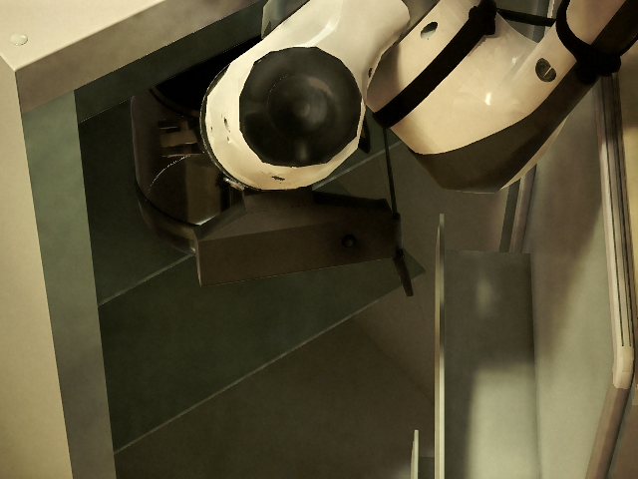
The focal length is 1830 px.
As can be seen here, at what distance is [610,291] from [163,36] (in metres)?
0.334

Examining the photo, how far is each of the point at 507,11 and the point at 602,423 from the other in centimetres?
26.7

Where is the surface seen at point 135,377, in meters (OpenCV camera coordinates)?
(-0.170, 0.127, 1.689)

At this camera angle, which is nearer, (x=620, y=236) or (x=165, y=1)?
(x=620, y=236)

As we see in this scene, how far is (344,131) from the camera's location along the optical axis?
3.378 feet

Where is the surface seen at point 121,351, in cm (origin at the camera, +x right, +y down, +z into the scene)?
(-18.4, 10.5, 170.7)

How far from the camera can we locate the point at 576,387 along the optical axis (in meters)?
1.224

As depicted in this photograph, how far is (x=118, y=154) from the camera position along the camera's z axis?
1575mm

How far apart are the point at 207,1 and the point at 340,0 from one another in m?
0.141

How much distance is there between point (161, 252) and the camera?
150.6 cm

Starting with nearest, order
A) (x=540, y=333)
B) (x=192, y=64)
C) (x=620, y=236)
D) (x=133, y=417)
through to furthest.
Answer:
1. (x=620, y=236)
2. (x=192, y=64)
3. (x=540, y=333)
4. (x=133, y=417)

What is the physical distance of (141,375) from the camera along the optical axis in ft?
5.546

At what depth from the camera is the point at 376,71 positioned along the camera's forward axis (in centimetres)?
107.8

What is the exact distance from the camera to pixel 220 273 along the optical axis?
1.202 meters

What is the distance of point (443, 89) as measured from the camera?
1.070 m

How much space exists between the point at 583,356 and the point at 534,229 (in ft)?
1.125

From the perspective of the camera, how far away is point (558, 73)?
1.022 metres

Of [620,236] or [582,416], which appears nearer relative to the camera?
[620,236]

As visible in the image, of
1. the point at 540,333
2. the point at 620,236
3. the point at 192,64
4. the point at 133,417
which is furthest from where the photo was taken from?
the point at 133,417

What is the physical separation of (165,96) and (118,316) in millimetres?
389

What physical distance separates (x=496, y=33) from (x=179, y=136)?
10.98 inches

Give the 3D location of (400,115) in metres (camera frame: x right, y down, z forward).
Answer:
(0.048, -0.074, 1.087)

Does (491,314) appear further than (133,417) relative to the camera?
No
